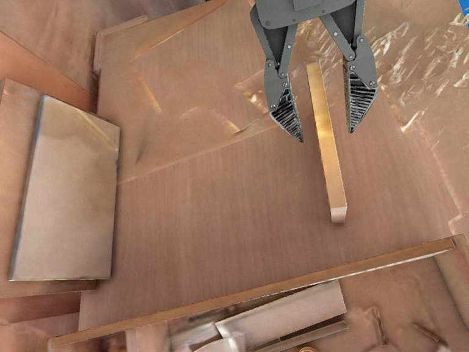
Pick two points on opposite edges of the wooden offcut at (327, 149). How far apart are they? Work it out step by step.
Actual span ≈ 18.5 cm
Edges: (313, 62), (340, 223)
Span in pixels = √((340 − 313)² + (223 − 62)²) = 163 px
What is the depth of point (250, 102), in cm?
48.0
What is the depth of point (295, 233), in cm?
40.4
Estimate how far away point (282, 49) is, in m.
0.29
